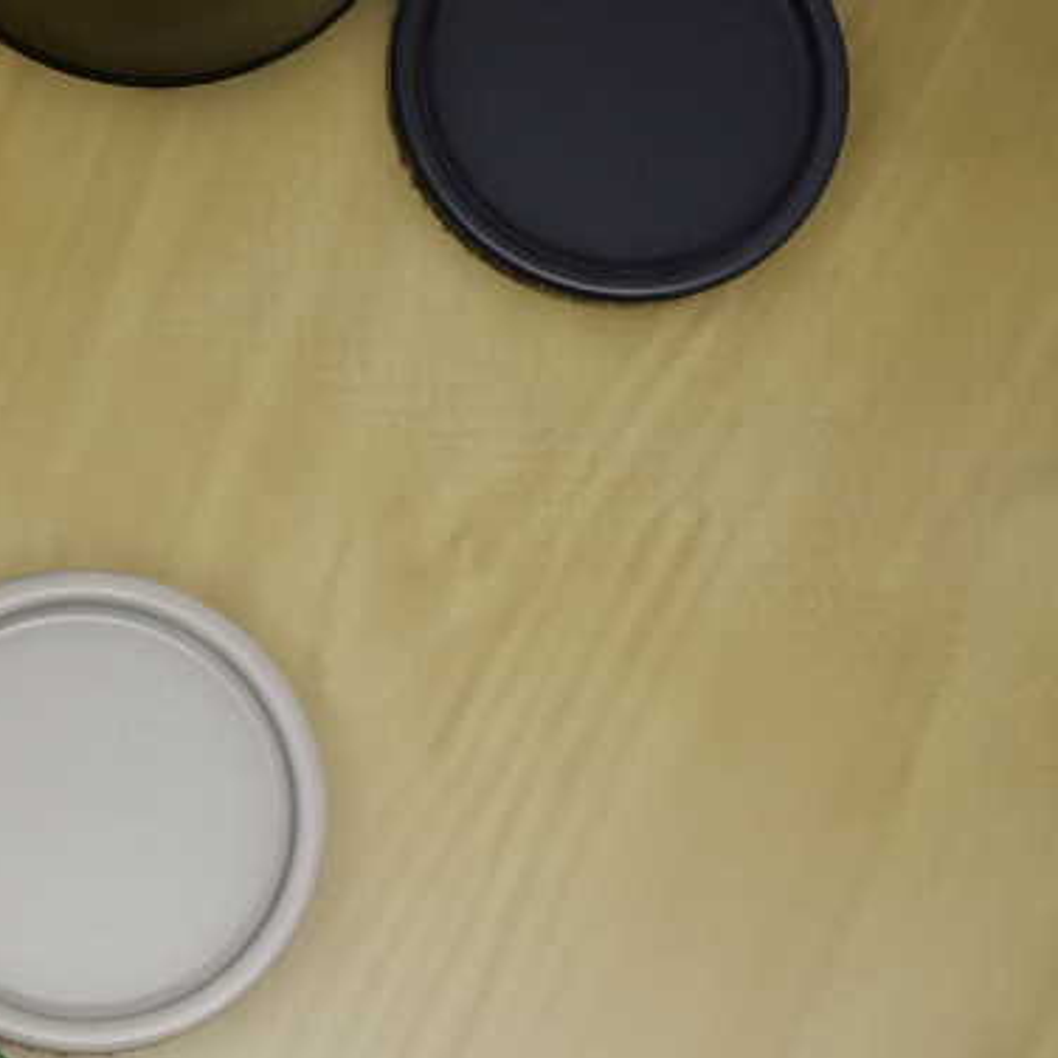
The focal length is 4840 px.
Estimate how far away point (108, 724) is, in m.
0.87
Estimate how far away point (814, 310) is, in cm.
89.8
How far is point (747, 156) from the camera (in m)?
0.90
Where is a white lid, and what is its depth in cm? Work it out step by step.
Location: (125, 775)
Edge pixels: (83, 568), (83, 1055)
Apparent size = 1055 - 568 = 487 px
True size ~ 8.8 cm
Distance from the camera = focal length * true size / apparent size = 4840 * 8.8 / 487 = 87.5 cm
